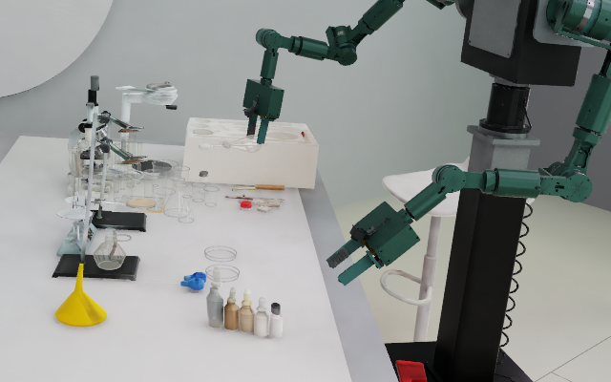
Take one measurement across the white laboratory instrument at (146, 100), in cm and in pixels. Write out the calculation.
Actual span ≈ 18.9 cm
Opposite edges: (122, 105), (177, 95)
Apparent span = sqrt((177 - 122)^2 + (105 - 95)^2) = 56 px
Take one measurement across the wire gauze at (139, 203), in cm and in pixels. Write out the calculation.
Actual span ≈ 11.5 cm
Opposite edges: (117, 203), (164, 205)
Apparent span = sqrt((164 - 117)^2 + (205 - 203)^2) = 47 px
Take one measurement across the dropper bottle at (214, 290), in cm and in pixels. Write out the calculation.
Actual span ≈ 13.6 cm
Opposite edges: (214, 267), (214, 327)
Apparent span = 327 - 267 = 60 px
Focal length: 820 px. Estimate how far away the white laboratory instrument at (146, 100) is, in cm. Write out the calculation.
Distance = focal length * actual span / apparent span = 820 * 18.9 / 56 = 276.7 cm
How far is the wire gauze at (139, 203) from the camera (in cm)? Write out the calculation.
Distance = focal length * actual span / apparent span = 820 * 11.5 / 47 = 200.6 cm
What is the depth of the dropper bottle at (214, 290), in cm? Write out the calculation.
Distance = focal length * actual span / apparent span = 820 * 13.6 / 60 = 185.9 cm
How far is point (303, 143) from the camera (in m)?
2.79
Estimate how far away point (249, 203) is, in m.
2.57
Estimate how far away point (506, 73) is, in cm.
204.3
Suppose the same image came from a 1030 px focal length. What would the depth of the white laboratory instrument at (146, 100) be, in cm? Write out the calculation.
Distance = focal length * actual span / apparent span = 1030 * 18.9 / 56 = 347.6 cm
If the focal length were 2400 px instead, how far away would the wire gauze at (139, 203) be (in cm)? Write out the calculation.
Distance = focal length * actual span / apparent span = 2400 * 11.5 / 47 = 587.2 cm
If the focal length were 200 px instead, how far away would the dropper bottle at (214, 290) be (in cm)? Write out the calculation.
Distance = focal length * actual span / apparent span = 200 * 13.6 / 60 = 45.3 cm
